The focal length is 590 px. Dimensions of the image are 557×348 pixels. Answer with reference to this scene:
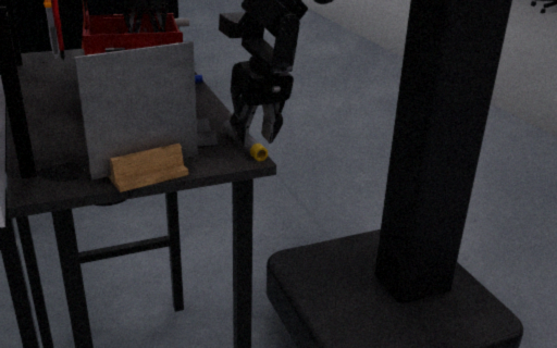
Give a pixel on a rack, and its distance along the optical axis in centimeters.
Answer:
(159, 161), 90.7 centimeters

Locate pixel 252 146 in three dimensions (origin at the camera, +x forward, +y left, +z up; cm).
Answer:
(97.3, 4.2, 4.6)

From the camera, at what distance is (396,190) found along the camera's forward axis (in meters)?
1.571

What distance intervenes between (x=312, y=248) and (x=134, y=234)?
784mm

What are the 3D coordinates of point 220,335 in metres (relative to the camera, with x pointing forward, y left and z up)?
(1.814, 0.179, -0.497)

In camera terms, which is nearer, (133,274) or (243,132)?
(243,132)

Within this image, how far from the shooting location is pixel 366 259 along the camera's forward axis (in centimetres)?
182.9

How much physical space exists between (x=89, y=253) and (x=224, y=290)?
1.644 ft

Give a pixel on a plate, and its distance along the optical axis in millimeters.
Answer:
(140, 120), 881 millimeters

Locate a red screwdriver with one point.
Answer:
[59,25]

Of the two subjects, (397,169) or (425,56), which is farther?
(397,169)

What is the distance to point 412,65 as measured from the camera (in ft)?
4.643

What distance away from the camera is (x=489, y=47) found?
135.4 centimetres

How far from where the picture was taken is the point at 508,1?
131.6 cm

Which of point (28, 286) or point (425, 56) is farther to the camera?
point (28, 286)

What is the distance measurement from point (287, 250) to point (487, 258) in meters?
0.840

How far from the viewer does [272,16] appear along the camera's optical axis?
2.658 feet

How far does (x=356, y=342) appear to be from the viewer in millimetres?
1512

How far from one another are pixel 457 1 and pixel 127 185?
2.689 ft

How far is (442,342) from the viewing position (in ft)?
4.992
